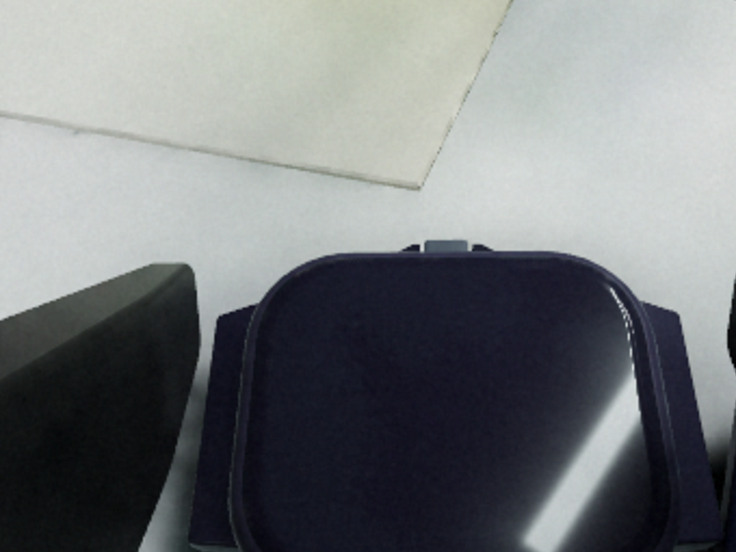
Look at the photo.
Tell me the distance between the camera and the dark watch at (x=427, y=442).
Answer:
Roughly 3.8 inches.
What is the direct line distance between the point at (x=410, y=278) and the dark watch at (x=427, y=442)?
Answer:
Roughly 0.8 inches.
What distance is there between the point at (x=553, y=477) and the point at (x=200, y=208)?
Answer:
Roughly 2.7 inches.
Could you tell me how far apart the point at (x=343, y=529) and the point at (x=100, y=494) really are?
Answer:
Roughly 1.3 inches.
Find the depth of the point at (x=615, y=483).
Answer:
Roughly 3.7 inches.
